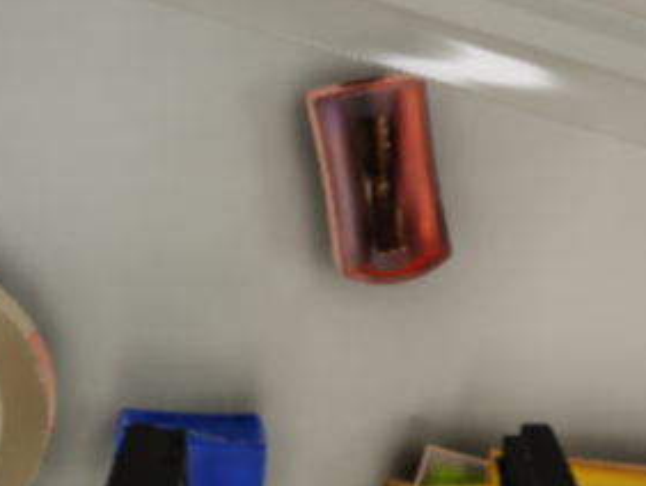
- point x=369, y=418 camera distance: 24.1 centimetres.
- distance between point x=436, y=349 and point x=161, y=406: 5.1 centimetres.
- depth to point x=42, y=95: 22.4 centimetres.
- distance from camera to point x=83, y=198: 22.8 centimetres.
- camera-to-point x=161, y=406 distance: 23.7 centimetres.
